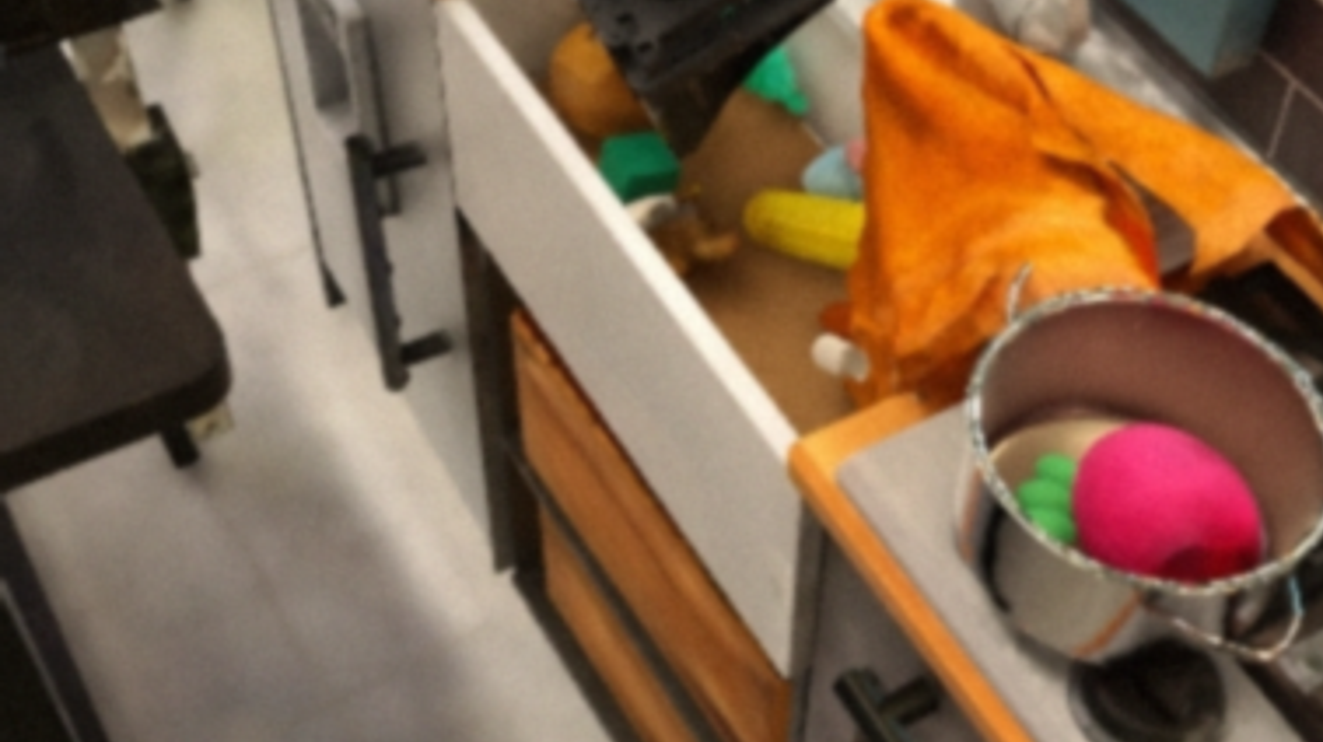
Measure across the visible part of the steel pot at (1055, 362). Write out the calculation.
Physical size ~ 13.7 cm
Opposite edges: (1098, 664), (1190, 297)
Size in the image = sqrt((1190 - 1098)**2 + (664 - 297)**2) = 378 px
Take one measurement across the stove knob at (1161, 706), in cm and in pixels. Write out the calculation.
Physical size ~ 4.9 cm
Opposite edges: (1088, 711), (1228, 703)
Size in the image = sqrt((1228 - 1088)**2 + (711 - 703)**2) = 140 px
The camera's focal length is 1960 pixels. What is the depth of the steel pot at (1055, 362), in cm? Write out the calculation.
Depth = focal length * physical size / size in the image = 1960 * 13.7 / 378 = 71.0 cm
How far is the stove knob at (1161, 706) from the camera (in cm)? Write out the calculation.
Depth = focal length * physical size / size in the image = 1960 * 4.9 / 140 = 68.6 cm
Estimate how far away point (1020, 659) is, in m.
0.697
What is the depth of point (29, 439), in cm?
57.5
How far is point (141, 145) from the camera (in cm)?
71.7
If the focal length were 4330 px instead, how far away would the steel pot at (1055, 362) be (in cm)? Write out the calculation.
Depth = focal length * physical size / size in the image = 4330 * 13.7 / 378 = 156.9 cm
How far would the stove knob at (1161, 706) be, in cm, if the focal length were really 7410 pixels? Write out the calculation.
Depth = focal length * physical size / size in the image = 7410 * 4.9 / 140 = 259.4 cm
